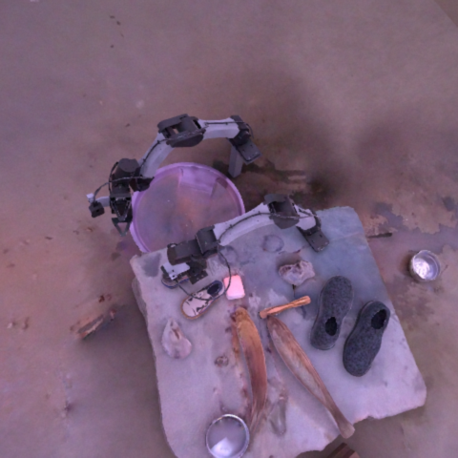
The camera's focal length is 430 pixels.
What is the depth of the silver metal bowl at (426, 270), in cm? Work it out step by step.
Actual size ≈ 15.3 cm
Opposite edges: (424, 249), (424, 281)
Apparent size = 281 - 249 = 32 px
Distance = focal length · actual size / apparent size = 430 · 15.3 / 32 = 205.6 cm
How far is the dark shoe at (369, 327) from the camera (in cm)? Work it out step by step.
Actual size ≈ 27.6 cm
Opposite edges: (349, 373), (381, 302)
Apparent size = √((381 - 349)² + (373 - 302)²) = 78 px
Distance = focal length · actual size / apparent size = 430 · 27.6 / 78 = 152.2 cm
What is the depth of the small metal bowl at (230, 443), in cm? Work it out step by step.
Actual size ≈ 14.3 cm
Opposite edges: (205, 436), (248, 436)
Apparent size = 248 - 205 = 43 px
Distance = focal length · actual size / apparent size = 430 · 14.3 / 43 = 143.0 cm
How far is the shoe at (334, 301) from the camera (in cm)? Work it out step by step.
Actual size ≈ 27.9 cm
Opposite edges: (322, 350), (341, 275)
Apparent size = √((341 - 322)² + (350 - 275)²) = 77 px
Distance = focal length · actual size / apparent size = 430 · 27.9 / 77 = 155.8 cm
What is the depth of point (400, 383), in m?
1.562
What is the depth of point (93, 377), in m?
1.682
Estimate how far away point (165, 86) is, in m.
2.130
